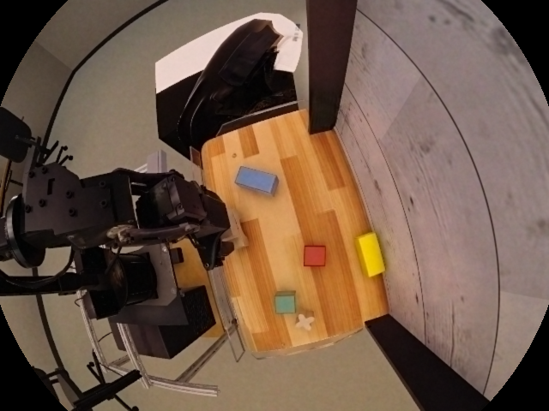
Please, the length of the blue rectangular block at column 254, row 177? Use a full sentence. The longest measurement of the blue rectangular block at column 254, row 177 is around 65mm.
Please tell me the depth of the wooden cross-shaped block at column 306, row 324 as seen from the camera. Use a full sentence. From the lens, the wooden cross-shaped block at column 306, row 324 is about 251mm away.
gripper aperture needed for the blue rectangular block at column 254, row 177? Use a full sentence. The width across the blue rectangular block at column 254, row 177 works out to 32mm.
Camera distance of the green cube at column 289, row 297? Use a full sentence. In this image, the depth of the green cube at column 289, row 297 is roughly 261mm.
